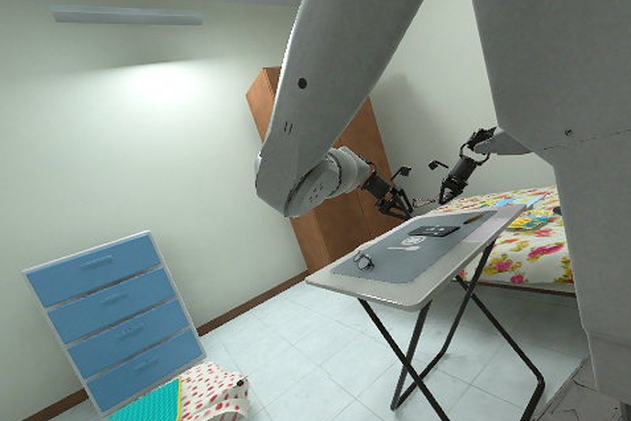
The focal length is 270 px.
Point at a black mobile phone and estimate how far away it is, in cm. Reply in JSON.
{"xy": [422, 232], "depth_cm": 85.4}
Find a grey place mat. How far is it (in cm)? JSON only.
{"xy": [409, 254], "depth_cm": 72.8}
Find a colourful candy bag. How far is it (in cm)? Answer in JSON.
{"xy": [532, 219], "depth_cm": 110.5}
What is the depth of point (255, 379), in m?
1.41
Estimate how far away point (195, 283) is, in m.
2.17
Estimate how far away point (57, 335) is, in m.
1.43
